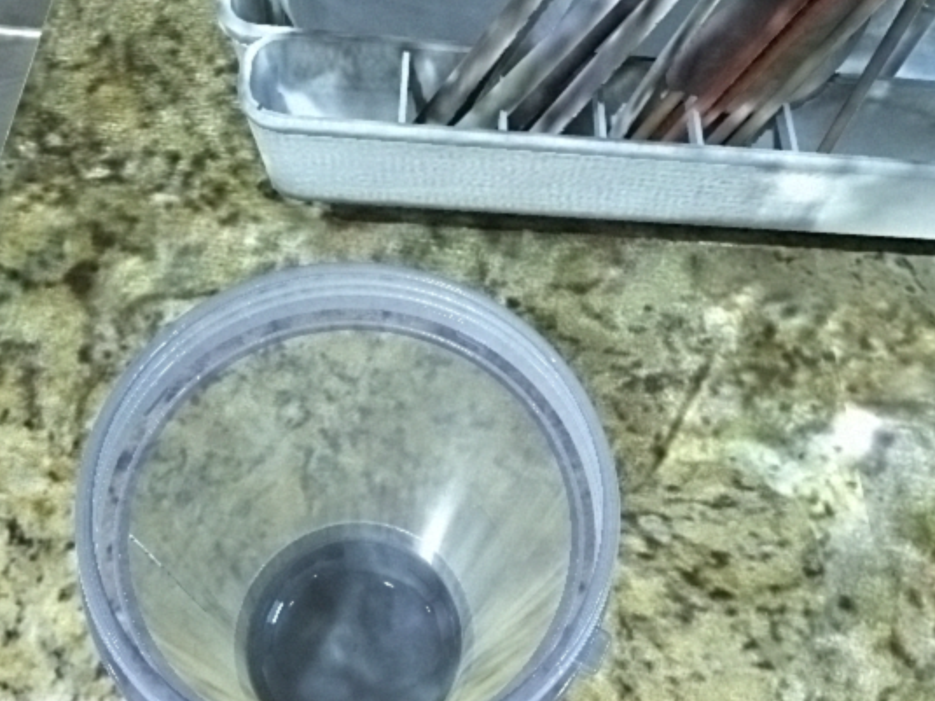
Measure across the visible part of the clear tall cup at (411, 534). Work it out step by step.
Actual size ≈ 9.5 cm
Opposite edges: (75, 534), (620, 534)
Apparent size = 620 - 75 = 545 px
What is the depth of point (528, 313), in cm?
36.6
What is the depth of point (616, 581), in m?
0.317
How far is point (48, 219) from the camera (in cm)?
36.1
